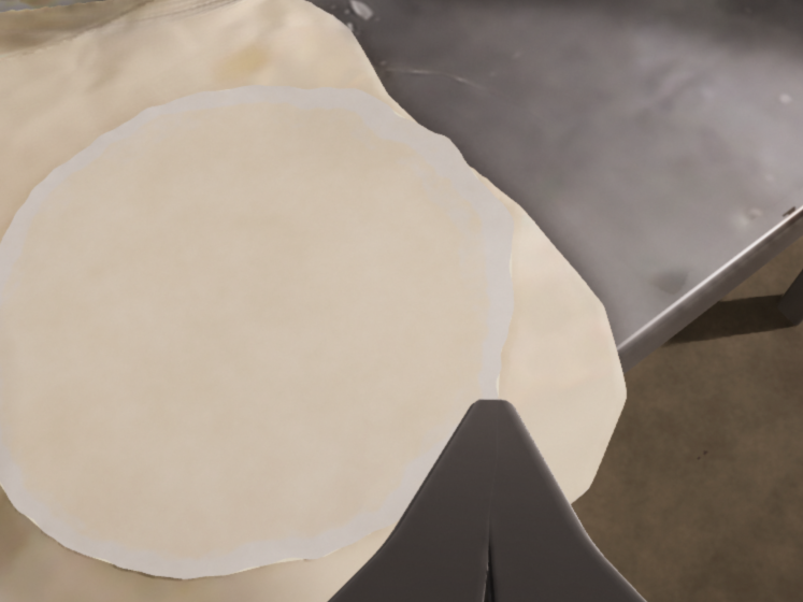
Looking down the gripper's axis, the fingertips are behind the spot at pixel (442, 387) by 13.8 centimeters.
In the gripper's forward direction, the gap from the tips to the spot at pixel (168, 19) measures 28.8 centimeters.
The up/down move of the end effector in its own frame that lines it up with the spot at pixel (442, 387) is 10.3 centimeters down.
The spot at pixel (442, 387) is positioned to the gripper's left.
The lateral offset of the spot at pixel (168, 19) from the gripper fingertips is 14.8 centimeters left.
